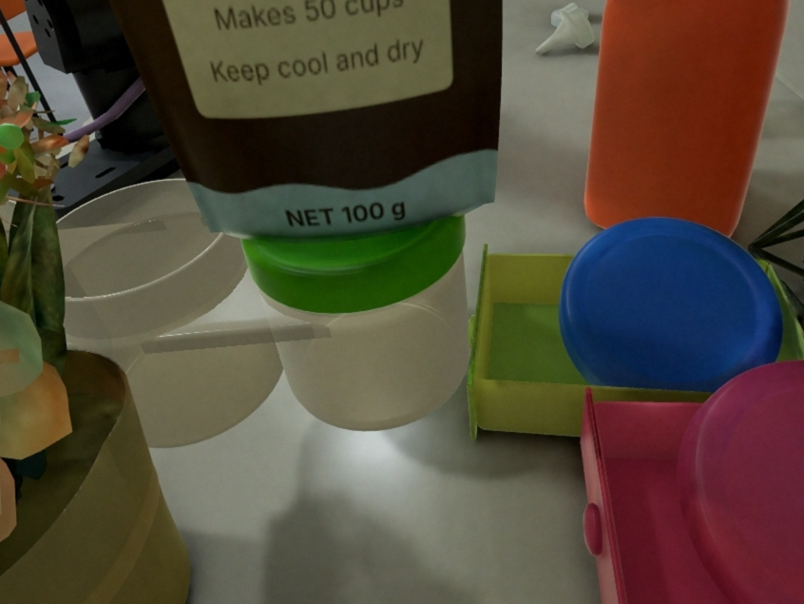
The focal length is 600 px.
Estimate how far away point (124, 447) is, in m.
0.15
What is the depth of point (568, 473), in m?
0.22
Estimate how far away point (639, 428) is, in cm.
21.2
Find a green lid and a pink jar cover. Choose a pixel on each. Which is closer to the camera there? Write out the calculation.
Green lid: pixel (331, 287), depth ≈ 19.2 cm
Pink jar cover: pixel (776, 534), depth ≈ 16.9 cm
Depths: 16.9 < 19.2
Closer to the camera: pink jar cover
